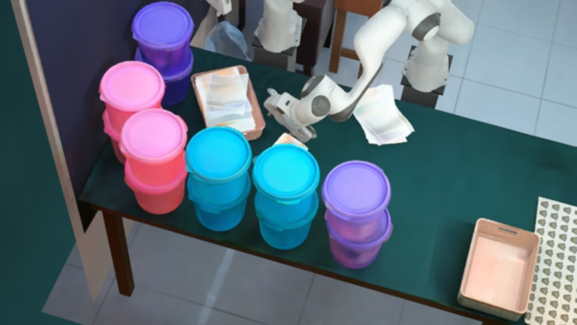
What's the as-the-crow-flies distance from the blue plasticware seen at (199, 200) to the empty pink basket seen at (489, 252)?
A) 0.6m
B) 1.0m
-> B
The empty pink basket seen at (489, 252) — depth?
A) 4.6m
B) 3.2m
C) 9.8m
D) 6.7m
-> B
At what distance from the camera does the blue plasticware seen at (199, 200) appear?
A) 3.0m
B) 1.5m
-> A
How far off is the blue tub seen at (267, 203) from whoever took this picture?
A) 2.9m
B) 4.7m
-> A
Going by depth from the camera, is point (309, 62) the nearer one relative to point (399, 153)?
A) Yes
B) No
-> B
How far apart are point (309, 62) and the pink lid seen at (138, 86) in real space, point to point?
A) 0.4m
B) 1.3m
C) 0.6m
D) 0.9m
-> B
